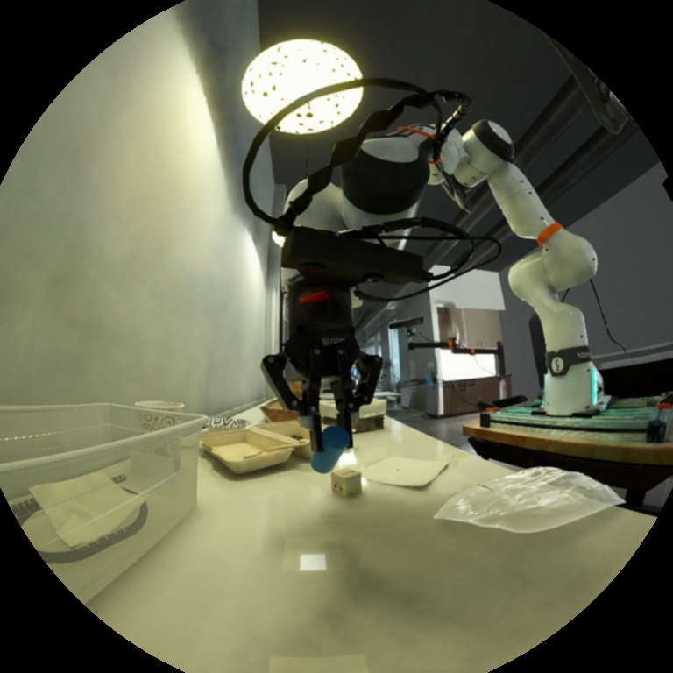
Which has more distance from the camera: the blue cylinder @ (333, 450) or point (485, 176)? point (485, 176)
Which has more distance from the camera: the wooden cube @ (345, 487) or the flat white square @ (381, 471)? the flat white square
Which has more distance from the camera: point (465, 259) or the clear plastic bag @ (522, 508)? point (465, 259)
